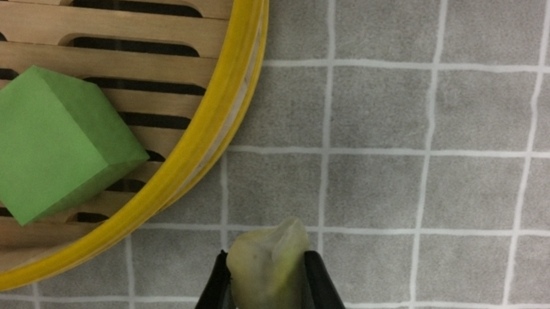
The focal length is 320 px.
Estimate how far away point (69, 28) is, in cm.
11.9
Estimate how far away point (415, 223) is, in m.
0.16
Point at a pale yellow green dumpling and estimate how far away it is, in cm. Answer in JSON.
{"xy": [273, 262], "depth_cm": 9.8}
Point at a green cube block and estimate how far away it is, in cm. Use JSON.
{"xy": [32, 159], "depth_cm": 9.3}
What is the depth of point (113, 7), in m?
0.14
